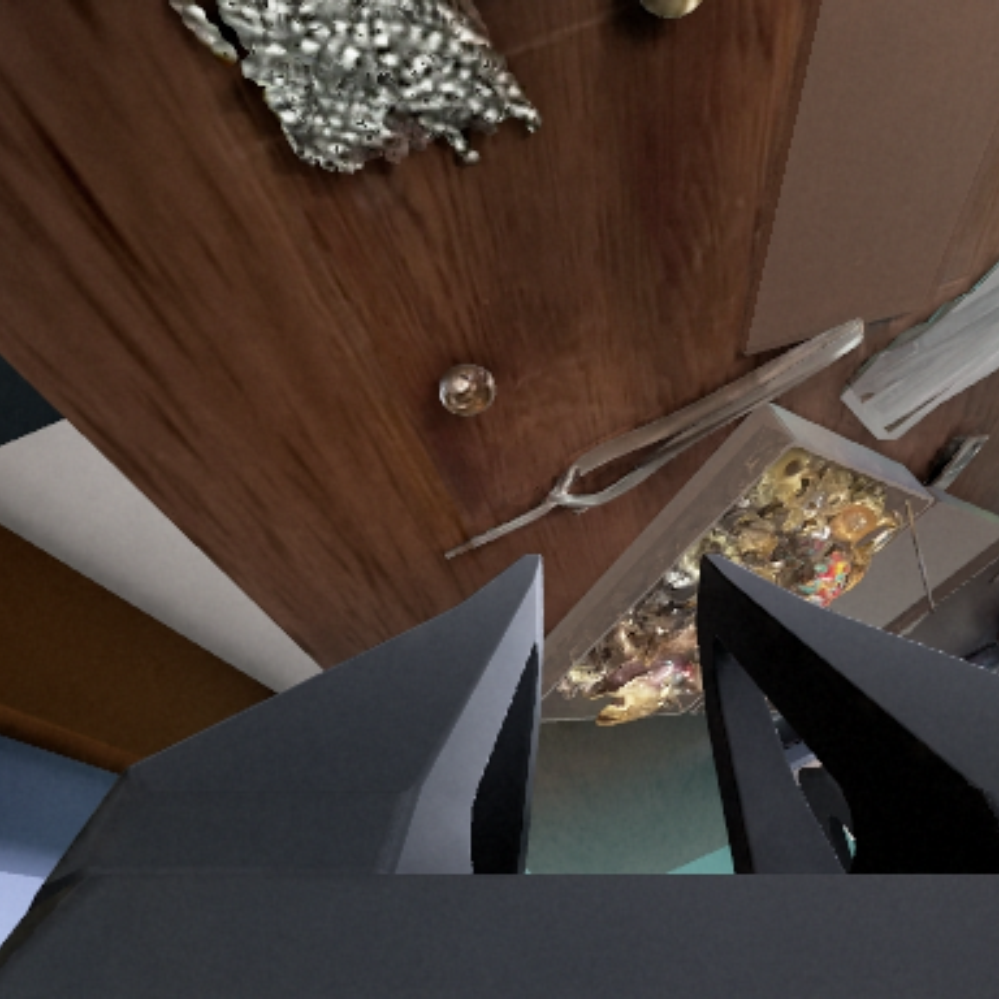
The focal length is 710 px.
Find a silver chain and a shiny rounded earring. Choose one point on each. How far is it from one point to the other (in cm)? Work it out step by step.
Silver chain: at (378, 102), depth ≈ 10.3 cm
Shiny rounded earring: at (459, 396), depth ≈ 14.6 cm
Difference in the image plane ≈ 3.7 cm
Depth difference = 14.6 - 10.3 = 4.3 cm
Total distance = √(difference in the image plane² + depth difference²) = √(3.7² + 4.3²) = 5.7 cm
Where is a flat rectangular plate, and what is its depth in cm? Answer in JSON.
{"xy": [839, 230], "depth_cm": 15.7}
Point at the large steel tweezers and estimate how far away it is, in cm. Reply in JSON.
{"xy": [755, 383], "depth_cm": 18.3}
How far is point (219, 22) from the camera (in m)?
0.095
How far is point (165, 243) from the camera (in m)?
0.112
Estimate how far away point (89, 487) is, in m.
1.041
